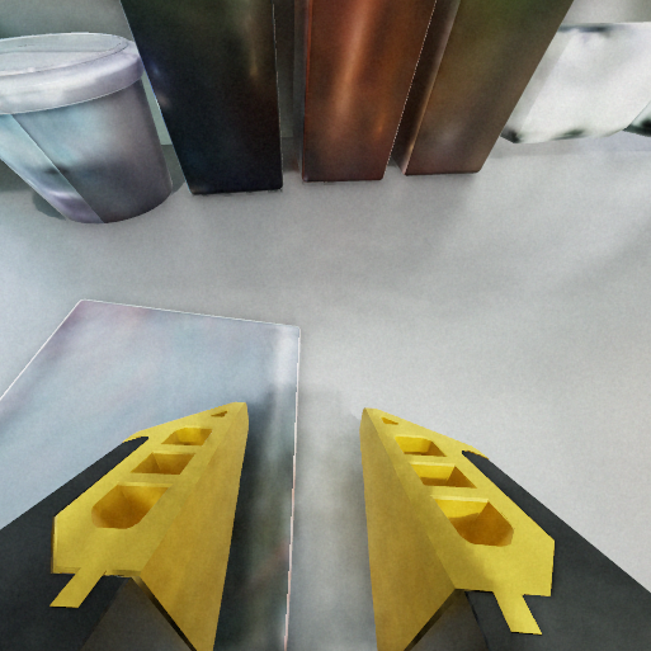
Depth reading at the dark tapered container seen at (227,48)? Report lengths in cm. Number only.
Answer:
16.7
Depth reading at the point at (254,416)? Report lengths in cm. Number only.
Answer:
11.4
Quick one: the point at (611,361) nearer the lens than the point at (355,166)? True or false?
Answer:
True
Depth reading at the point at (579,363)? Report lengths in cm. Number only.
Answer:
16.1
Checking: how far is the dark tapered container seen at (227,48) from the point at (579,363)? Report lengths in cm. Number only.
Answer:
29.6
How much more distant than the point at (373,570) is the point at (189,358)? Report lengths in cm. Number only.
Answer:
6.0
